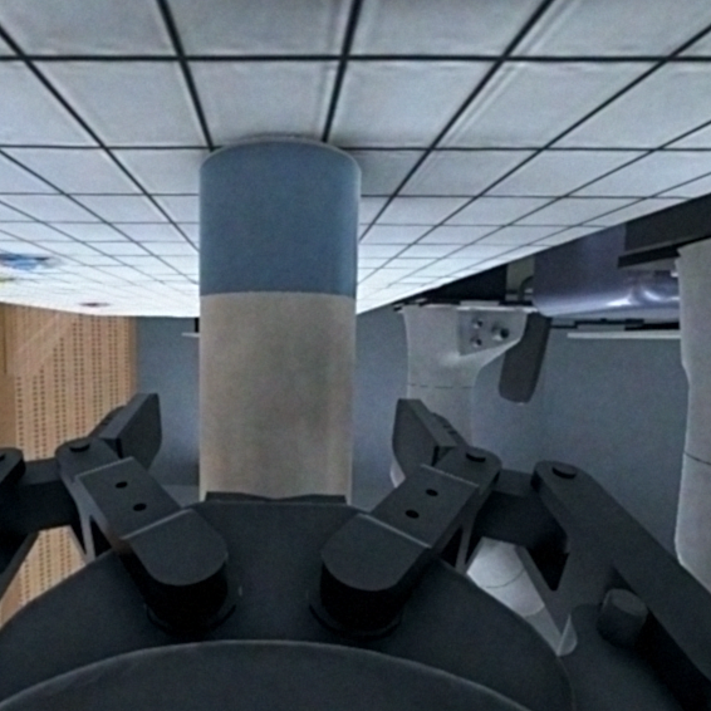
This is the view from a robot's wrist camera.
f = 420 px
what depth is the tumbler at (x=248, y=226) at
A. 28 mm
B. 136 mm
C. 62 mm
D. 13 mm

B

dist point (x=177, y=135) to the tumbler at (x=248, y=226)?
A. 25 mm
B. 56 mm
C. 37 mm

C

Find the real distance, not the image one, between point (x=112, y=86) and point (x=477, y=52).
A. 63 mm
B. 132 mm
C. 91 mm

C

